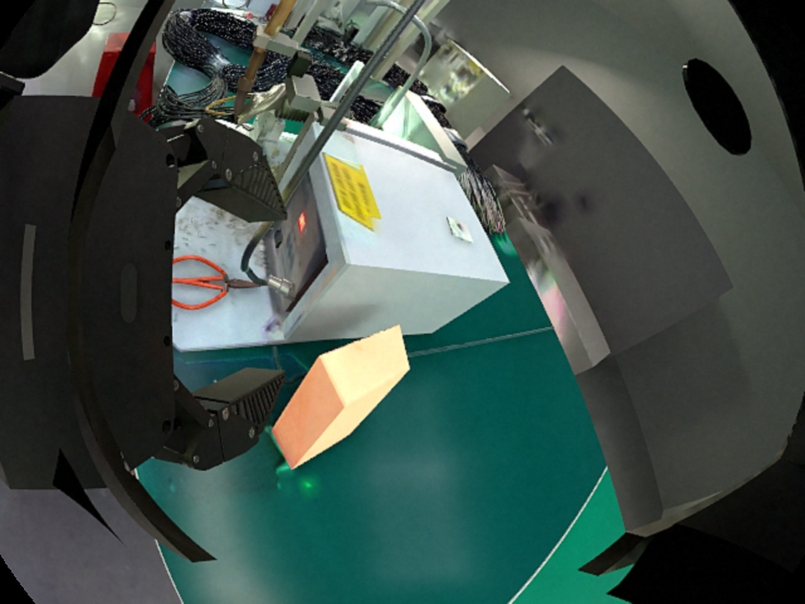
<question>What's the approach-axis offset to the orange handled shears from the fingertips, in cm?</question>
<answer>Around 12.5 cm</answer>
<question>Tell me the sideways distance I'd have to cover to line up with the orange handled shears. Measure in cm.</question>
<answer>Left by 9.5 cm</answer>
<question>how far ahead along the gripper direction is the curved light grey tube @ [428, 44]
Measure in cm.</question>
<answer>Around 14.5 cm</answer>
